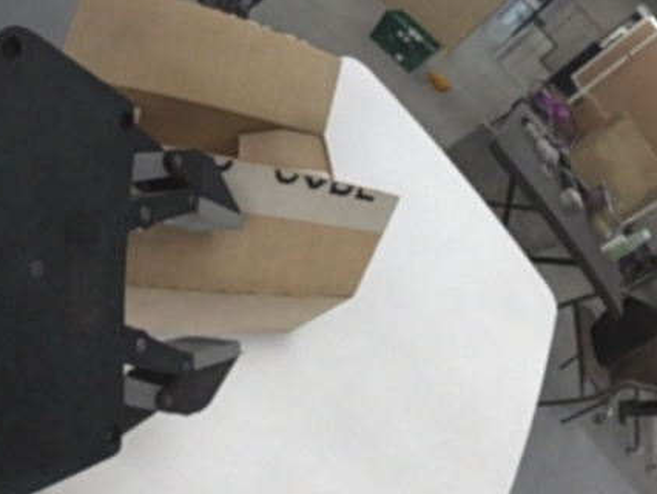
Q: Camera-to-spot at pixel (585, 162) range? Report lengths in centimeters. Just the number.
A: 128.4
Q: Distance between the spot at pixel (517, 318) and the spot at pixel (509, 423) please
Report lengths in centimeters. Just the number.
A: 17.1
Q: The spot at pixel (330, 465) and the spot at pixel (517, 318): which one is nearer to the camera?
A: spot at pixel (330, 465)
